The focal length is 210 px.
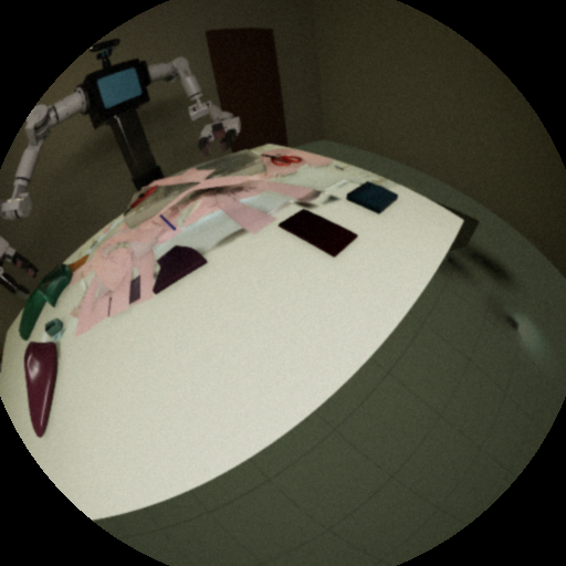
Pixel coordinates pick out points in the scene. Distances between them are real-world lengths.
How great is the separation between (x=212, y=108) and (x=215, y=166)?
630 mm

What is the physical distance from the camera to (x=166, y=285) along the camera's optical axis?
35.6 cm

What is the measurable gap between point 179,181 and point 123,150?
623mm

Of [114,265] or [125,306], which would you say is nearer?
[125,306]

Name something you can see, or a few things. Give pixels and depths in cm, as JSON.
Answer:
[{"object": "dark maroon phone", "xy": [310, 221], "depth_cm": 41.7}, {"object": "grey cutting block", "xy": [239, 164], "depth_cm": 59.6}]

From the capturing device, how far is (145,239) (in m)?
0.471

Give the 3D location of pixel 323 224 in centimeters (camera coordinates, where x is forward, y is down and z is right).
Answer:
(40.6, -11.7, 8.1)

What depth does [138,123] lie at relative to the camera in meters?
0.656

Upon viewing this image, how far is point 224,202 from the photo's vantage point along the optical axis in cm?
51.9

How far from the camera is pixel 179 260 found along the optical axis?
15.02 inches

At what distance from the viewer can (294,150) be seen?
733 mm

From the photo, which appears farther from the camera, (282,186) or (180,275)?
(282,186)

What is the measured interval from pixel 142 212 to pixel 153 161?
1.975 feet

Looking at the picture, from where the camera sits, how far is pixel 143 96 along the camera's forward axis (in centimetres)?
57.4

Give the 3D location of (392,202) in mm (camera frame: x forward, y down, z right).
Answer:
(450, -200, 275)

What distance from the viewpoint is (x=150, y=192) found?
567 millimetres

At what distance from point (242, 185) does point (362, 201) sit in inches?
13.70

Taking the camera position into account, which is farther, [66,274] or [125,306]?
[66,274]
